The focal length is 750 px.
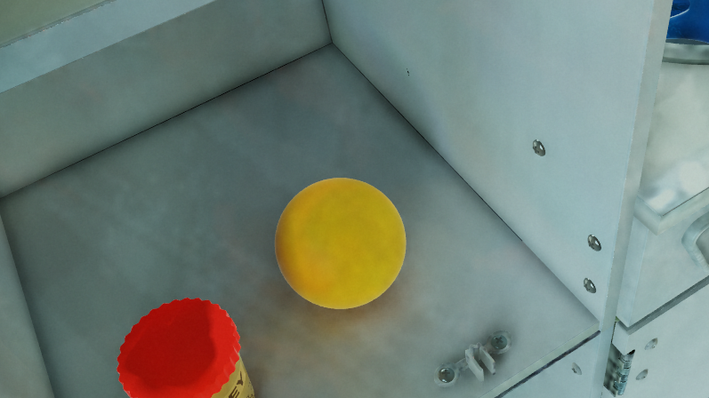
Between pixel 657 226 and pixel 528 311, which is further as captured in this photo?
pixel 528 311

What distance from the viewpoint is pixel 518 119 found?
12.70 inches

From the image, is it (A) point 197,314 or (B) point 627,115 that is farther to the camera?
(A) point 197,314

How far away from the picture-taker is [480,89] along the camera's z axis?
0.342 metres

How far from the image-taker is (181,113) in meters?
0.496

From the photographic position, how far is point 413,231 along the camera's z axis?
0.399 meters

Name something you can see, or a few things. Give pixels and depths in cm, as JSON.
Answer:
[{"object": "ball", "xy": [335, 267], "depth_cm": 33.2}]

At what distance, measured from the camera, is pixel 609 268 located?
0.312 metres

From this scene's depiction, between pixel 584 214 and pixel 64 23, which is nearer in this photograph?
pixel 64 23

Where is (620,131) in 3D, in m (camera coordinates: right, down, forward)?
(0.093, -0.024, 0.257)

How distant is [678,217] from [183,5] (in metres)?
0.212

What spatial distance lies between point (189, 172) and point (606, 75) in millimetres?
281

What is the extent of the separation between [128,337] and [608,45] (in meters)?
0.222

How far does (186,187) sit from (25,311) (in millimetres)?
110

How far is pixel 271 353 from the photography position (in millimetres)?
366

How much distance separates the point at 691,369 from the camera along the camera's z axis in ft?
1.426

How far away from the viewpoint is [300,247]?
0.336 metres

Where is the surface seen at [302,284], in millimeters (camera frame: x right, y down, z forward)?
(-23, 39, 343)
